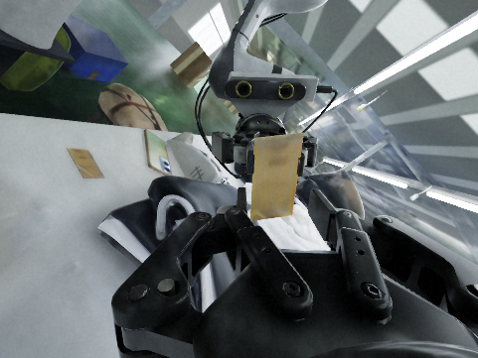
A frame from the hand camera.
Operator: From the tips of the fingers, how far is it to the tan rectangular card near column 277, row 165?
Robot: approx 2.7 centimetres
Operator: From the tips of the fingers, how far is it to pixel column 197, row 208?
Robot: approx 23.4 centimetres
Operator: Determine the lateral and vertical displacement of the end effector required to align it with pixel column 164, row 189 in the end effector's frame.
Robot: left by 16.5 centimetres, down by 7.4 centimetres
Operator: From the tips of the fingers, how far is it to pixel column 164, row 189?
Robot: approx 25.8 centimetres
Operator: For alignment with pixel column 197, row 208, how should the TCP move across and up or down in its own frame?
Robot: left by 10.8 centimetres, down by 10.8 centimetres
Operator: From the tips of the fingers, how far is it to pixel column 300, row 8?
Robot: approx 42.0 centimetres
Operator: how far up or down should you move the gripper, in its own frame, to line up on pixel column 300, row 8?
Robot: up by 25.6 centimetres
